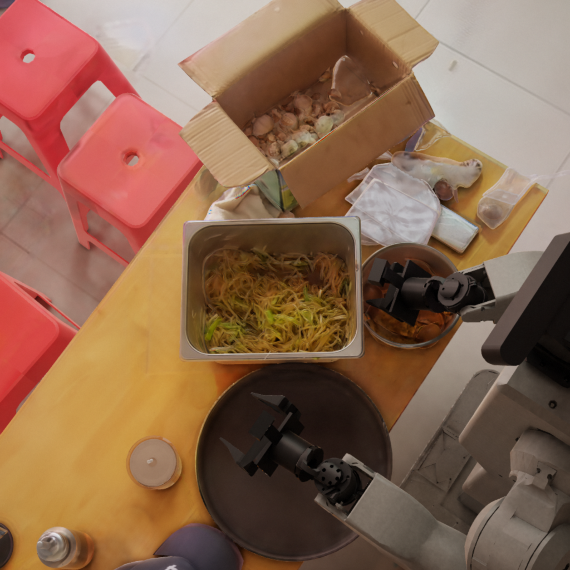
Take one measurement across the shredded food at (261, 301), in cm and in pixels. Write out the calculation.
True size ≈ 27.2 cm
Edges: (206, 301), (349, 301)
Size in pixels = 349 - 206 = 143 px
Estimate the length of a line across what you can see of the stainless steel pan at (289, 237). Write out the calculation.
True size ≈ 32.3 cm
Edges: (180, 293), (362, 288)
Size in pixels = √((362 - 180)² + (293 - 288)²) = 182 px
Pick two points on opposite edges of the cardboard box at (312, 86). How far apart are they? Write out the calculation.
True size ≈ 49.3 cm
Edges: (202, 162), (413, 18)
Size in pixels = √((413 - 202)² + (162 - 18)²) = 255 px
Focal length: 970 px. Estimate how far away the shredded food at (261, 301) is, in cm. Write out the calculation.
Distance from the camera = focal length · true size / size in pixels = 970 · 27.2 / 143 = 184.5 cm
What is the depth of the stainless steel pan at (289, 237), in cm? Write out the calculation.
Distance from the camera = focal length · true size / size in pixels = 970 · 32.3 / 182 = 172.1 cm
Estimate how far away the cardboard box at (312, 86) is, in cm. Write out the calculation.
Distance from the camera = focal length · true size / size in pixels = 970 · 49.3 / 255 = 187.5 cm
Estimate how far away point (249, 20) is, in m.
1.826
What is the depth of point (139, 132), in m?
2.330
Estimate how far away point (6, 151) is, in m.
2.729
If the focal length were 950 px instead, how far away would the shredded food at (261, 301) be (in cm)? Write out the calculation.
Distance from the camera = focal length · true size / size in pixels = 950 · 27.2 / 143 = 180.7 cm
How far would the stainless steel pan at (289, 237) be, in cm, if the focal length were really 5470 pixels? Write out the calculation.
Distance from the camera = focal length · true size / size in pixels = 5470 · 32.3 / 182 = 970.8 cm
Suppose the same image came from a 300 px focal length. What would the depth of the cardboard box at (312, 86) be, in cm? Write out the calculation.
Distance from the camera = focal length · true size / size in pixels = 300 · 49.3 / 255 = 58.0 cm
